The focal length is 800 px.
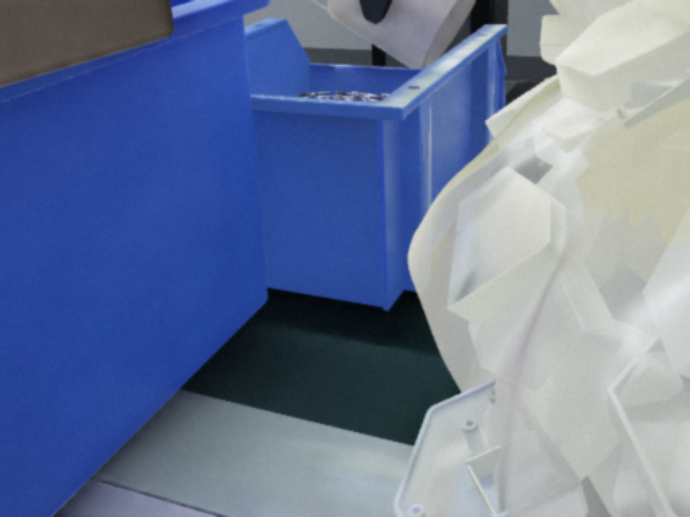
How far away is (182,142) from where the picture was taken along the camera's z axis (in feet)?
0.826

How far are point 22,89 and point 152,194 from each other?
2.74 inches

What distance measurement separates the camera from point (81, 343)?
8.70 inches

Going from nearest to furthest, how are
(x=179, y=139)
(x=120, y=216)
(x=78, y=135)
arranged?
(x=78, y=135), (x=120, y=216), (x=179, y=139)

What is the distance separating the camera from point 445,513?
211mm

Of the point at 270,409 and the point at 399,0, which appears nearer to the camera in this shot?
the point at 270,409

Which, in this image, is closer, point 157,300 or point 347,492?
point 347,492

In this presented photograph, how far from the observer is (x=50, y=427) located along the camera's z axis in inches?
8.44

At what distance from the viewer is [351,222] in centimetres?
30.5

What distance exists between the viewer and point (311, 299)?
1.076 ft

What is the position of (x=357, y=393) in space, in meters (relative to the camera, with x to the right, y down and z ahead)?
(0.004, 0.045, 0.268)

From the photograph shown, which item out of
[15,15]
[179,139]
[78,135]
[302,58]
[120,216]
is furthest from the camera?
[302,58]

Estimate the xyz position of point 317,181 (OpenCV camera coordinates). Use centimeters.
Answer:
(-1.0, -2.9, 30.3)

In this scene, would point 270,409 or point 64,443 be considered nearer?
point 64,443

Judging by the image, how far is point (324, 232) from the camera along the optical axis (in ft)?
1.025

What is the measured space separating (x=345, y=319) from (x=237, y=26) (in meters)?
0.116

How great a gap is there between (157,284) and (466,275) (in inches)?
3.79

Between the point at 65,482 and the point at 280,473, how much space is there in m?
0.060

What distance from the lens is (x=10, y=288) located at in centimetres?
19.4

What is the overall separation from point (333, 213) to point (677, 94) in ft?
0.430

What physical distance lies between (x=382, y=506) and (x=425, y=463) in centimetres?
1.7

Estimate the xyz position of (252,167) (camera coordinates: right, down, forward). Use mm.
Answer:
(-34, -34, 296)

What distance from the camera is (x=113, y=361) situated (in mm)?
236
